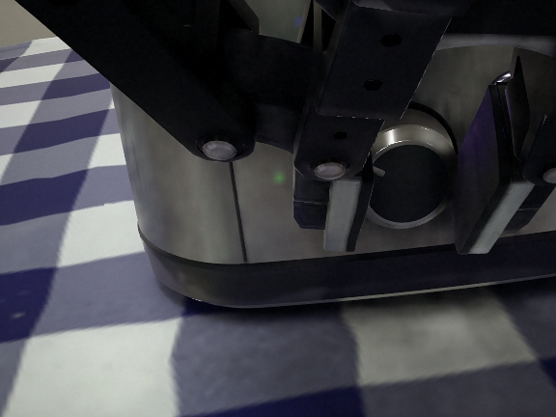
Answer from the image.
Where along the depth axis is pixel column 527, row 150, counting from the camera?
12.0 centimetres.
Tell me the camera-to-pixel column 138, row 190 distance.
20.0 centimetres.
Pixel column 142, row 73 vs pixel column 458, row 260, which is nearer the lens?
Pixel column 142, row 73.
